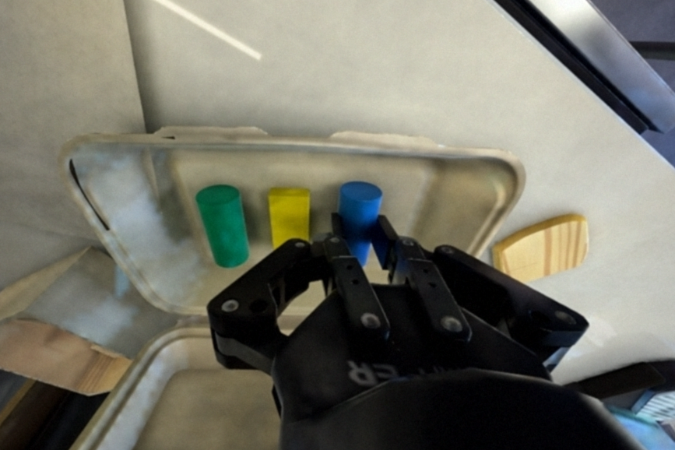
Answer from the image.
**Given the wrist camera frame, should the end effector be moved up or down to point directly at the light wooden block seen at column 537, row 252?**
down

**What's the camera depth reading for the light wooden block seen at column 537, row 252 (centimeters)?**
20.3

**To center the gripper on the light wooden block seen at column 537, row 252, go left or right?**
right

